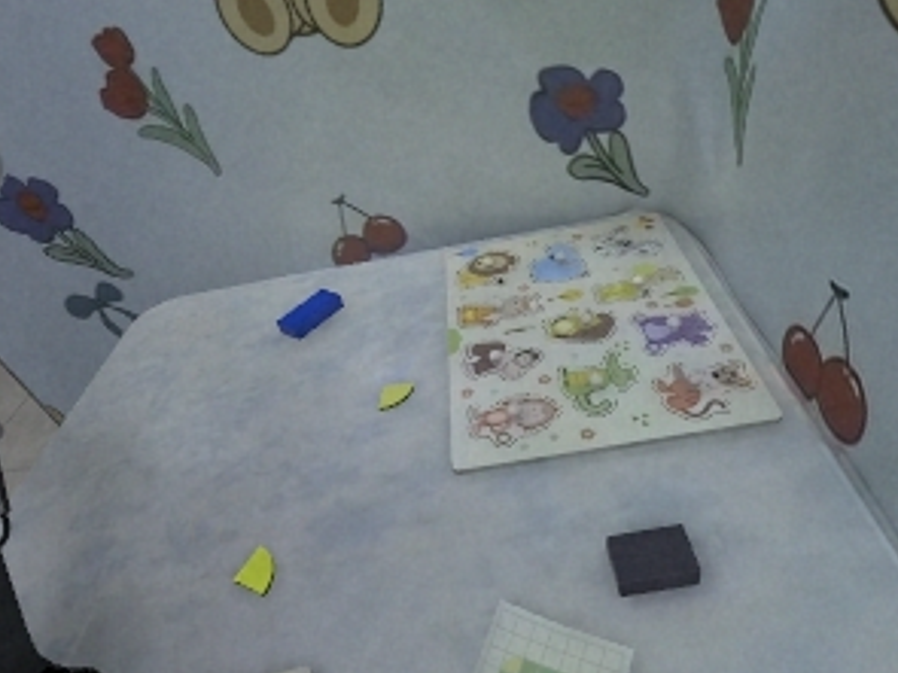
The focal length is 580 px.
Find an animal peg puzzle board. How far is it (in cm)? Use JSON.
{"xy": [616, 433], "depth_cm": 39.9}
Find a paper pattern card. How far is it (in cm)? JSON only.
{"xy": [543, 668], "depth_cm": 29.8}
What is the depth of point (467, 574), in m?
0.347
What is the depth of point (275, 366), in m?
0.541
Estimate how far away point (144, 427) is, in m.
0.509
